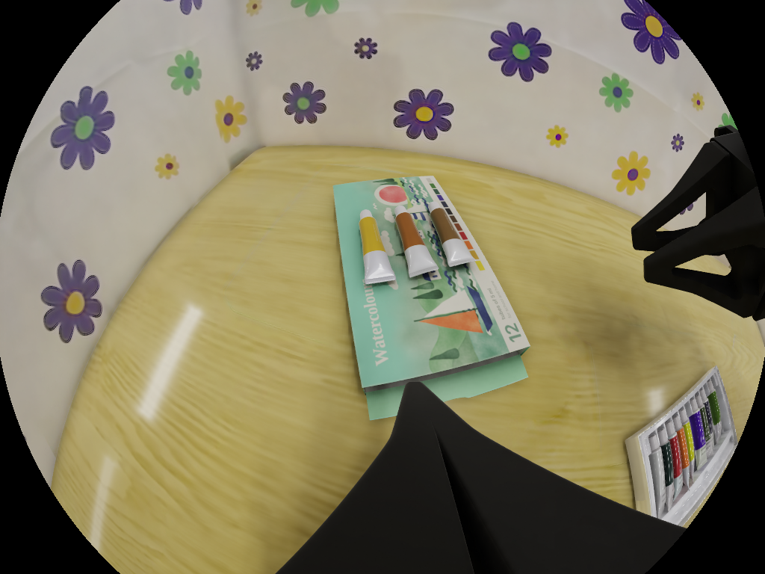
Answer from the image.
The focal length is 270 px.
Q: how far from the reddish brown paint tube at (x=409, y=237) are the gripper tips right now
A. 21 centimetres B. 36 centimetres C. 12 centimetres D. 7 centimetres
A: C
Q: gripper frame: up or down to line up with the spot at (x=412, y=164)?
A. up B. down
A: A
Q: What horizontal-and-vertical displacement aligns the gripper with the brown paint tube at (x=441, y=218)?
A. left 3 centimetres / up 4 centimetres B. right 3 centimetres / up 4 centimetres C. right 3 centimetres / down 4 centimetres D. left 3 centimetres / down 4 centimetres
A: B
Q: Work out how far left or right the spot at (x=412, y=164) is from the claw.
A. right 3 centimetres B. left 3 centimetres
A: A
